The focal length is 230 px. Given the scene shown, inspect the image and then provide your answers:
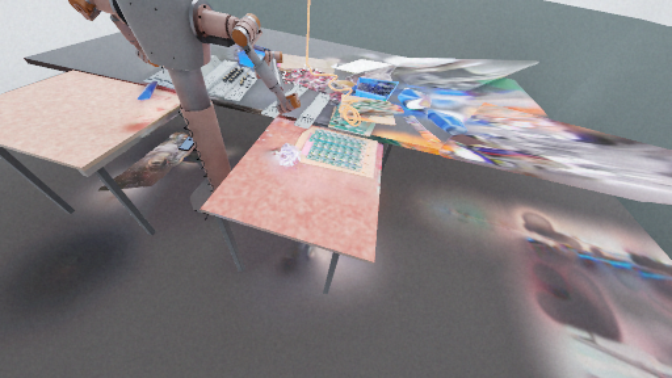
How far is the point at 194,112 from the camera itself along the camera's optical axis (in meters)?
1.311

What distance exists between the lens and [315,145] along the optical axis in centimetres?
138.5

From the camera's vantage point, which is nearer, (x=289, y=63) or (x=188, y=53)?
(x=188, y=53)

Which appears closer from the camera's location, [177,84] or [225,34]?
[225,34]

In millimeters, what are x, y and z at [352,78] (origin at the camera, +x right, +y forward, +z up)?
(145, 2011, 978)

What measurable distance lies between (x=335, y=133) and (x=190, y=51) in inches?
33.63

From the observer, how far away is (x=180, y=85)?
1208mm

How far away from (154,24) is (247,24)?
1.305 feet

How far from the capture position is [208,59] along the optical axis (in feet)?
3.922

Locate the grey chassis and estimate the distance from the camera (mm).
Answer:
[314,109], 1646 mm

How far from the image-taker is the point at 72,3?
1023 mm

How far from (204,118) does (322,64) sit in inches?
48.99

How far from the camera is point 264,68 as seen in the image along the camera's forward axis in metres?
1.088

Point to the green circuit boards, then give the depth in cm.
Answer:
(324, 152), 135.8 cm

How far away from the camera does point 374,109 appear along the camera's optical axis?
5.107ft

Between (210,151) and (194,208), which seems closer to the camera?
(210,151)

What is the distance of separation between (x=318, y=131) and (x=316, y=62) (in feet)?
3.430

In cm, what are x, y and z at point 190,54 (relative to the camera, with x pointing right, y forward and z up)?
(-68.4, 107.5, 63.4)

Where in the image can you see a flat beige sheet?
(366,166)

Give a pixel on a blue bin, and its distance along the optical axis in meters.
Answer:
(385, 92), 1.822 meters

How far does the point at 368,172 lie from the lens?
4.275ft
